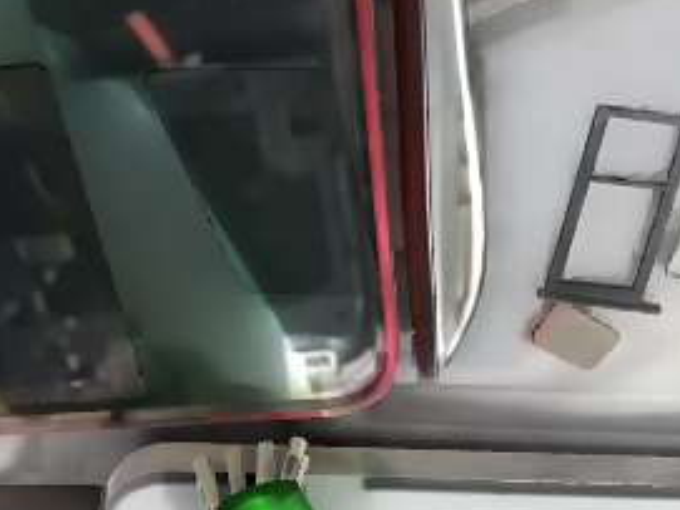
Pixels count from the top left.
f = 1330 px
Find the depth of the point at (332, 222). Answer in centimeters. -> 18.7 cm
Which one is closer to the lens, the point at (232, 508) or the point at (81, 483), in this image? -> The point at (232, 508)
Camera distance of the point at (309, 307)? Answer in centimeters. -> 19.5 cm
